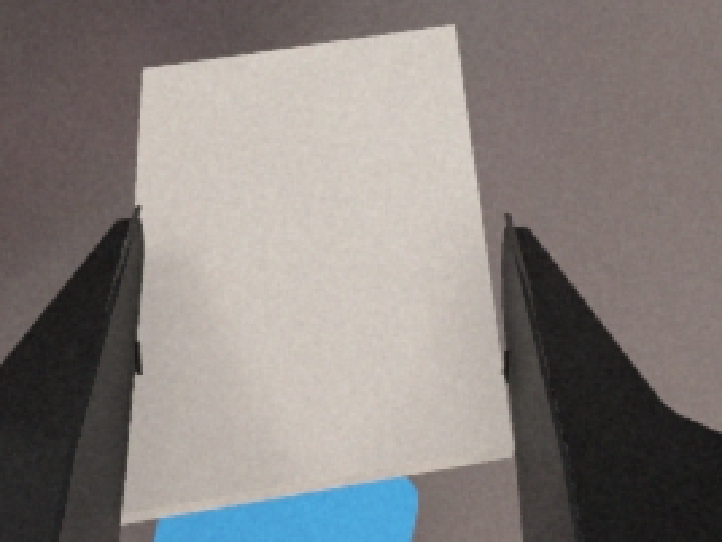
The distance of the off-white rectangular card at [313, 368] from the surface at [602, 351] is about 2.5 cm.
From the surface at [321, 338] to the surface at [691, 513] it is 4.0 cm.
Comparing the surface at [238, 184] with the surface at [691, 513], the object at greater depth is the surface at [238, 184].
